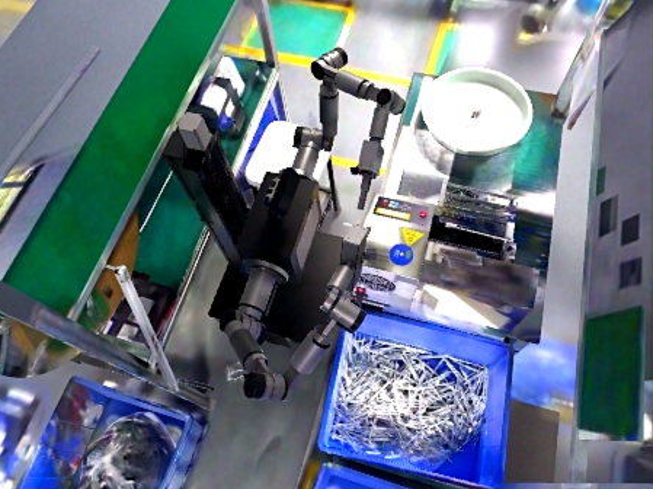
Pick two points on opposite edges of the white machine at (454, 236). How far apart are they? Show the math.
Real span ≈ 44.9 cm
Opposite edges: (434, 324), (467, 186)
Span in pixels = √((467 - 434)² + (324 - 186)²) = 142 px
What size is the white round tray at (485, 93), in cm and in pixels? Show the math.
Real span ≈ 40.0 cm
Opposite edges: (421, 112), (531, 112)
Span in pixels = 531 - 421 = 110 px
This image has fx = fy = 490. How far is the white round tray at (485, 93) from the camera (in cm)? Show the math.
Distance from the camera = focal length · real span / span in pixels = 490 · 40.0 / 110 = 178.2 cm
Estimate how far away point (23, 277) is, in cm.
114.7
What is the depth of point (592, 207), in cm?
127.4
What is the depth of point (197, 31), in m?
1.573
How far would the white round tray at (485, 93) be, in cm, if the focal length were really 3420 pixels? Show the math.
Distance from the camera = focal length · real span / span in pixels = 3420 · 40.0 / 110 = 1243.6 cm
